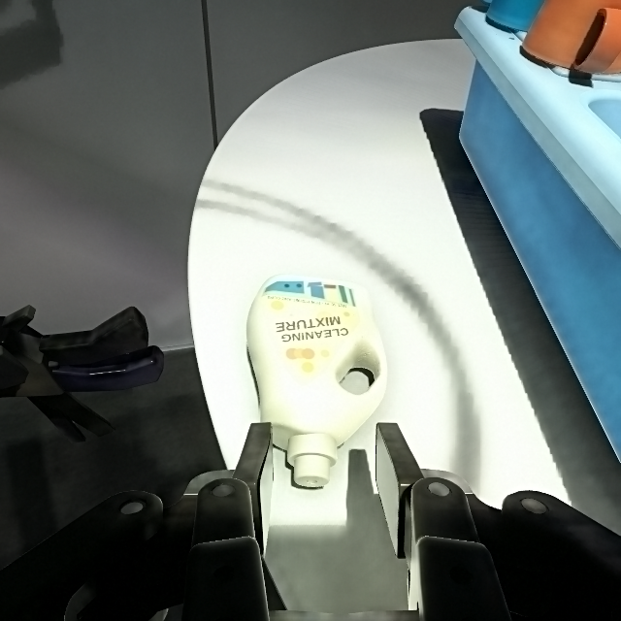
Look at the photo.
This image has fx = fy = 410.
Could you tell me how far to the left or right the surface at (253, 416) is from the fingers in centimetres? 3.0 centimetres to the left, approximately.
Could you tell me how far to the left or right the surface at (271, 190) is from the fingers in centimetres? 3.4 centimetres to the left, approximately.
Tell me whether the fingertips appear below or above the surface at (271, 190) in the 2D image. In the 2D image, the fingertips are below the surface at (271, 190).
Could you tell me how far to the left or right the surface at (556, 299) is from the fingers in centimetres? 12.7 centimetres to the right, approximately.
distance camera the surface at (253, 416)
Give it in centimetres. Close to 18.3 centimetres.
